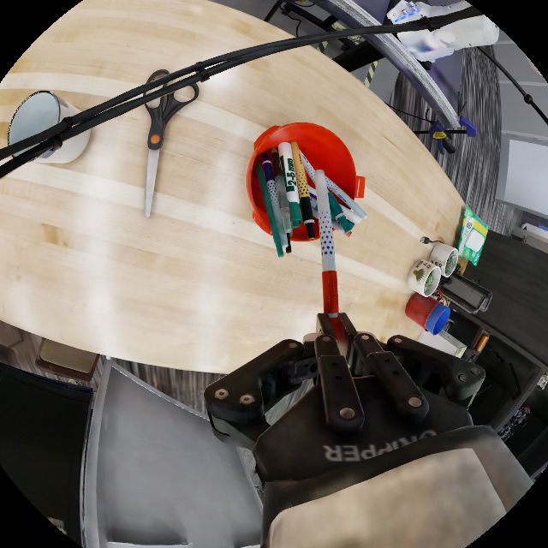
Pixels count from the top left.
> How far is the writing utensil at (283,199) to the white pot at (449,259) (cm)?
51.3
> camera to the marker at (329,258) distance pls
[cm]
16.3
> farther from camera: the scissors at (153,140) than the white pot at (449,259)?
nope
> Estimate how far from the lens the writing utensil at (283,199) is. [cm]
24.3
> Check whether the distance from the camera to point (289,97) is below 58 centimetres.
yep
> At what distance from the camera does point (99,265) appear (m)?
0.255
